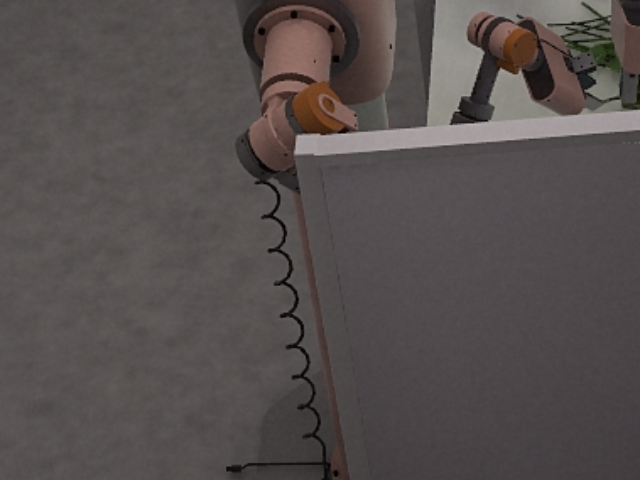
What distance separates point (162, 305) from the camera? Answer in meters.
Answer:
5.18
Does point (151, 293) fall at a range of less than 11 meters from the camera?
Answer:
yep
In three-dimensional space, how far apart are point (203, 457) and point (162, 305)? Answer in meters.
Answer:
0.40
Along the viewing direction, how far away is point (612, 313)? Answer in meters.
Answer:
3.46
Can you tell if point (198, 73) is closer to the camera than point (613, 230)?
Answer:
nope
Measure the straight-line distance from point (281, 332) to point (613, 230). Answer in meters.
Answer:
1.80
